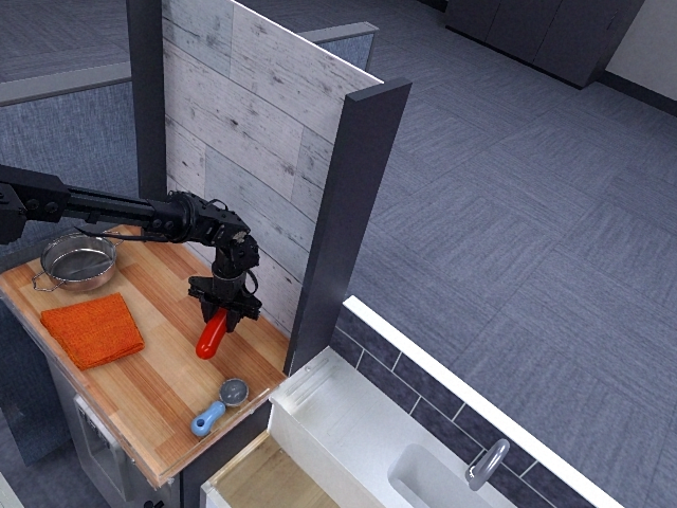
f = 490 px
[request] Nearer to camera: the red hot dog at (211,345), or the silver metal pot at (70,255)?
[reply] red hot dog
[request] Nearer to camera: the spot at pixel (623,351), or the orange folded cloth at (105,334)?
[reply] orange folded cloth at (105,334)
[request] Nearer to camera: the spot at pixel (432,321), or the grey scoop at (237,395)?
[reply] grey scoop at (237,395)
